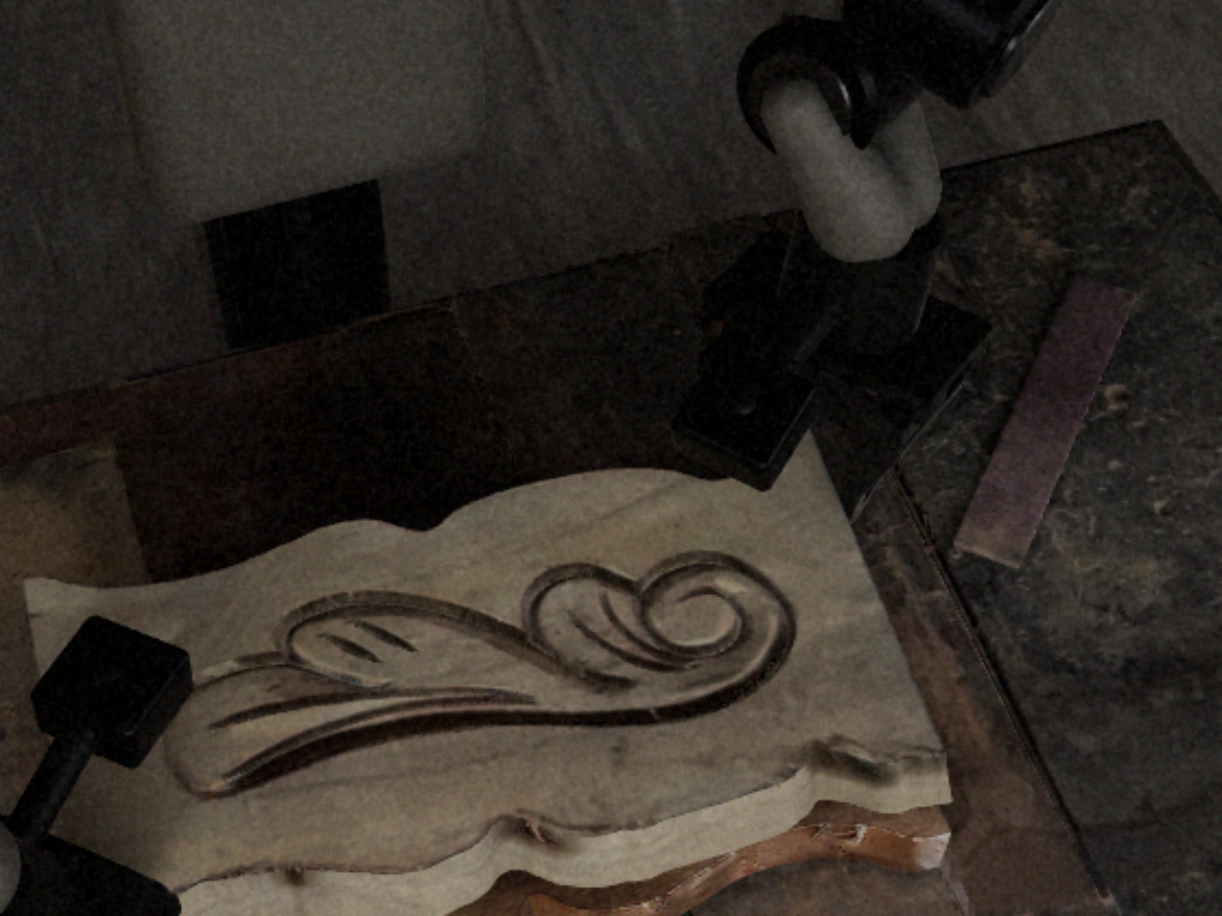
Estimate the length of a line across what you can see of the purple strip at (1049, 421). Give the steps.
Actual span ≈ 3.1 cm
Opposite edges: (1014, 406), (1077, 433)
Span in pixels = √((1077 − 1014)² + (433 − 406)²) = 69 px
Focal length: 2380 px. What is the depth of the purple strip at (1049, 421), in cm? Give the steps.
Depth = focal length × actual span ÷ span in pixels = 2380 × 3.1 ÷ 69 = 106.9 cm
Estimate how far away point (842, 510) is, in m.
0.98
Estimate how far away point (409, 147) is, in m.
1.14
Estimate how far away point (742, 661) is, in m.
0.94
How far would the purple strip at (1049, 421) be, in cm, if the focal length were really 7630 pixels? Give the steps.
Depth = focal length × actual span ÷ span in pixels = 7630 × 3.1 ÷ 69 = 342.8 cm
